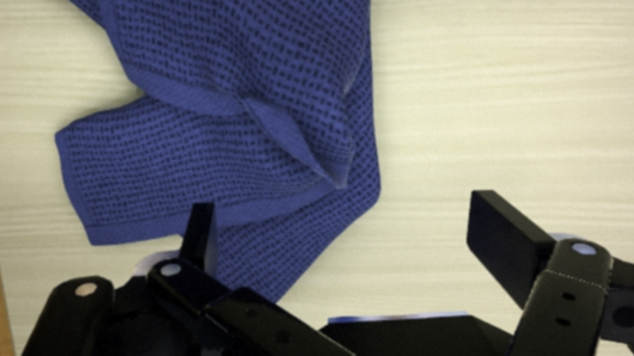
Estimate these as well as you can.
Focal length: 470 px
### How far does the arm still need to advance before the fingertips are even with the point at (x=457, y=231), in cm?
Roughly 11.5 cm.

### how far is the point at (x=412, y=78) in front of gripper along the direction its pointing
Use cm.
11.5 cm along the approach axis.

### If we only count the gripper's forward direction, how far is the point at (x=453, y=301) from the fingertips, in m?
The point at (x=453, y=301): 0.115 m.

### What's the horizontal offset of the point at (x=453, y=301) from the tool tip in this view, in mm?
Roughly 109 mm right for the point at (x=453, y=301).

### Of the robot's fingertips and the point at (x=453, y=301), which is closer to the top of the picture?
The robot's fingertips are closer to the top edge than the point at (x=453, y=301).

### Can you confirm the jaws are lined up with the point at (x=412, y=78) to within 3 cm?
no

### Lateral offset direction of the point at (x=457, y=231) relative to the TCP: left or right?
Right.

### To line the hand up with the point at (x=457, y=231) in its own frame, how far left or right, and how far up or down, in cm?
Go 10.4 cm right and 7.5 cm down.

